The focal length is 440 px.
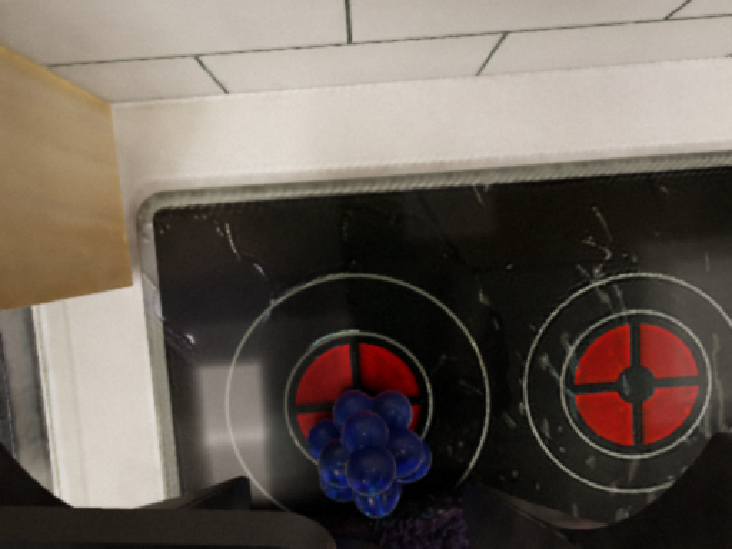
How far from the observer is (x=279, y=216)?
6.82 inches

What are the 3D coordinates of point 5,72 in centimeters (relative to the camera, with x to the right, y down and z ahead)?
(-10.1, -5.6, 12.2)

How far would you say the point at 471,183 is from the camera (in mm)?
172

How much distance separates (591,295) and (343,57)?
0.131 metres

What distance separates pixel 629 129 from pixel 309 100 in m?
0.129

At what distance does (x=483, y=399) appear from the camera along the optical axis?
17.9cm

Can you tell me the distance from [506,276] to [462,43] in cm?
8.7

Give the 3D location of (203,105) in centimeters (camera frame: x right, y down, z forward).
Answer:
(-6.5, -6.7, 17.4)

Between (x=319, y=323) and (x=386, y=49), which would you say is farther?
(x=319, y=323)

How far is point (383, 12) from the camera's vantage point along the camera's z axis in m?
0.120

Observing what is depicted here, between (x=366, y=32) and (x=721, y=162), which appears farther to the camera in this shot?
(x=721, y=162)

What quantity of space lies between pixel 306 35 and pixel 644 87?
0.136 metres

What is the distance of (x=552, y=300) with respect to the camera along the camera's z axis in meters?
0.176

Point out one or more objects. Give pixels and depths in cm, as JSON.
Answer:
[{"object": "blue grape bunch toy", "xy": [352, 455], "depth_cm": 15.3}]

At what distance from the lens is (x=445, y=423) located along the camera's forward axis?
0.180 metres

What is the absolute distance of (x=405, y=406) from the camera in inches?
6.57

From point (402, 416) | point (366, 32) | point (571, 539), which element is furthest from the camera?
point (402, 416)

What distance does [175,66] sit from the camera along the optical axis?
14.4 cm
